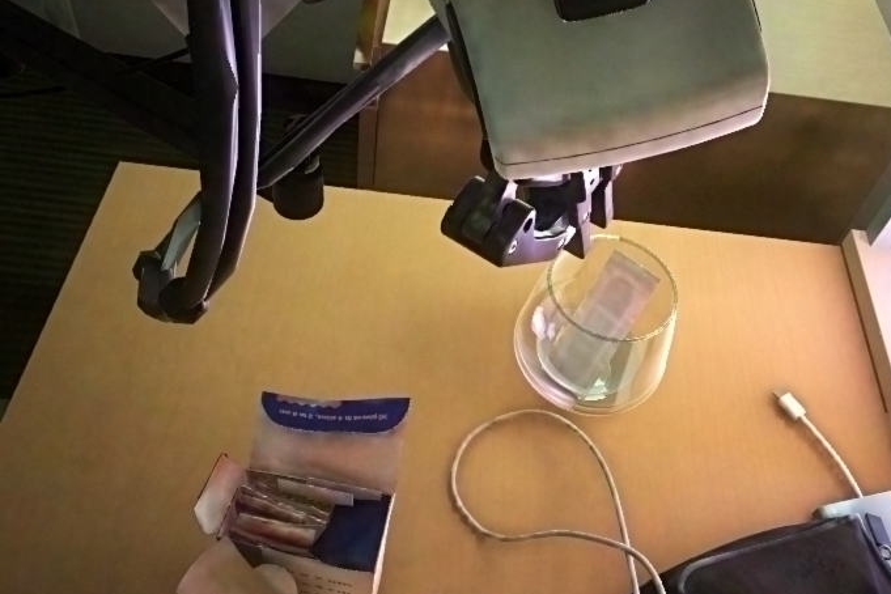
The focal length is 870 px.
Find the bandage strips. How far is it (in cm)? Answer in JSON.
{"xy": [315, 492], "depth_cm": 39.4}
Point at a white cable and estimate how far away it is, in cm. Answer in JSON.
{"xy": [470, 520], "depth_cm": 50.0}
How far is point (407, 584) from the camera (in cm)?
47.6
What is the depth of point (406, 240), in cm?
63.1
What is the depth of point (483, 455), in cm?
53.0
